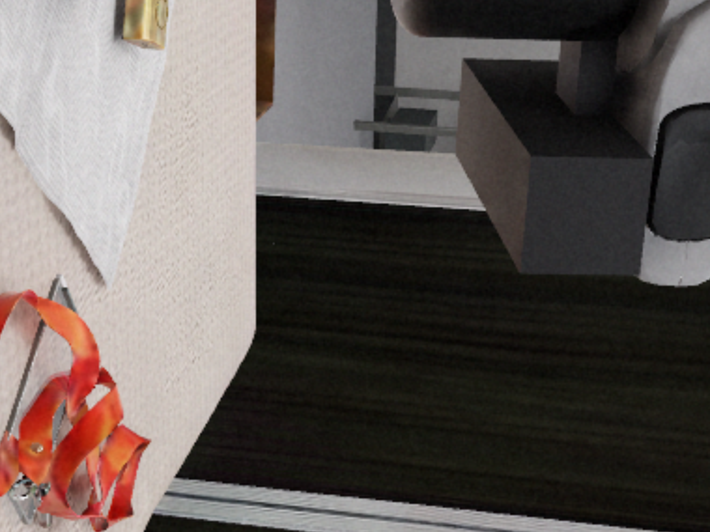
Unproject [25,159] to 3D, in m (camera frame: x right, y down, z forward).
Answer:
(-0.142, -0.046, 0.690)

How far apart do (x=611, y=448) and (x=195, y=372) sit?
1.178ft

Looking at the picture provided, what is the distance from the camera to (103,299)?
82.2cm

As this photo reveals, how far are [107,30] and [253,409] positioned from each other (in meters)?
0.536

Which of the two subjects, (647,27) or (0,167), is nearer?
(647,27)

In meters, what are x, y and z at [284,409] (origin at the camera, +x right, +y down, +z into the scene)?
(-0.055, 0.112, 1.258)

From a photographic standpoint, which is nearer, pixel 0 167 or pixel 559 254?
pixel 559 254

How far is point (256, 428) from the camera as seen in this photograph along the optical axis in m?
1.249

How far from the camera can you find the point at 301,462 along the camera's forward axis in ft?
4.010

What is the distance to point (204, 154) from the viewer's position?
100.1cm

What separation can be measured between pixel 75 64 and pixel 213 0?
0.271 metres

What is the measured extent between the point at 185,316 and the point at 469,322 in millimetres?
350

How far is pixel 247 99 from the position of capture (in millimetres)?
1103

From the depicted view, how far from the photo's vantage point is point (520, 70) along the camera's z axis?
0.400 metres

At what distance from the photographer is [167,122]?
910 mm

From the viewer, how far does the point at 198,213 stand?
1.001m
